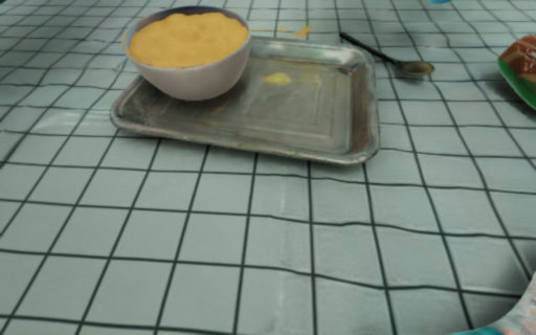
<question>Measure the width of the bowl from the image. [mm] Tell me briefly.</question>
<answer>Something like 105mm.</answer>
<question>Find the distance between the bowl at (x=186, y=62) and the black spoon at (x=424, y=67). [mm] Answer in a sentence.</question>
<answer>It comes to 260mm.</answer>
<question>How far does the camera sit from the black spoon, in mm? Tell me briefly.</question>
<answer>Looks like 251mm.</answer>
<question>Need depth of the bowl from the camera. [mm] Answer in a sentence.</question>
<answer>I'd say 204mm.</answer>
